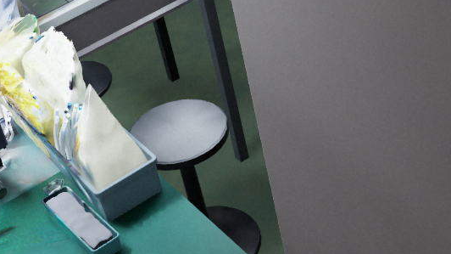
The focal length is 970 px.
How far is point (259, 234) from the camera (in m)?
3.04
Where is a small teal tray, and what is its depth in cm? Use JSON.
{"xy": [108, 250], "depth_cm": 196.6}
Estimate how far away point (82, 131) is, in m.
2.08
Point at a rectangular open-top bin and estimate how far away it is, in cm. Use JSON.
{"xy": [147, 181], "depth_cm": 206.7}
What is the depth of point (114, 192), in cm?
203.3
